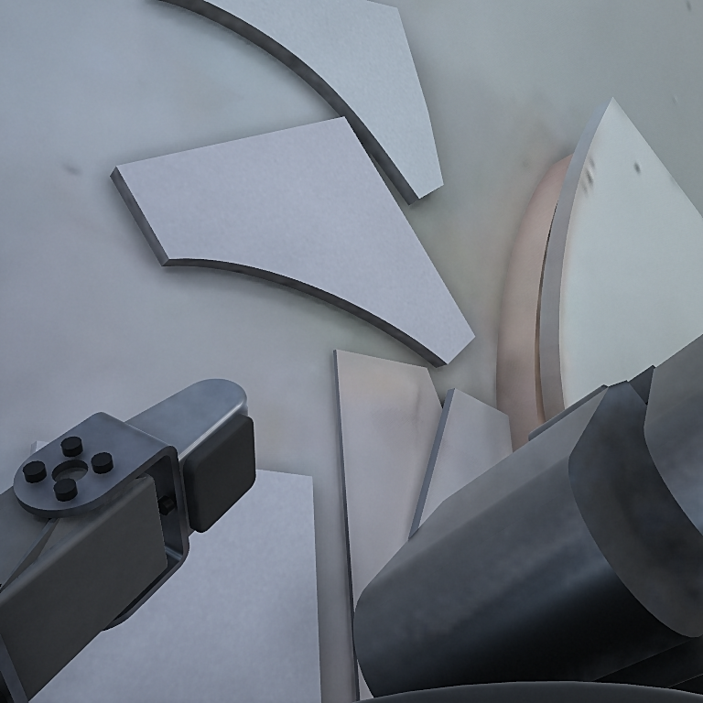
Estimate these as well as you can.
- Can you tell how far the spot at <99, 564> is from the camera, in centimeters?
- around 12.0 cm
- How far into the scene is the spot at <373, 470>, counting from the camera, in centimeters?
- around 32.4 cm
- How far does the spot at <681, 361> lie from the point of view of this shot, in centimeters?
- around 5.4 cm
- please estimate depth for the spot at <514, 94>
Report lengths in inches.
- around 18.9 in
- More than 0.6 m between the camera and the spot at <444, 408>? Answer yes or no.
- no
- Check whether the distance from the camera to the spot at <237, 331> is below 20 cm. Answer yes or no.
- no
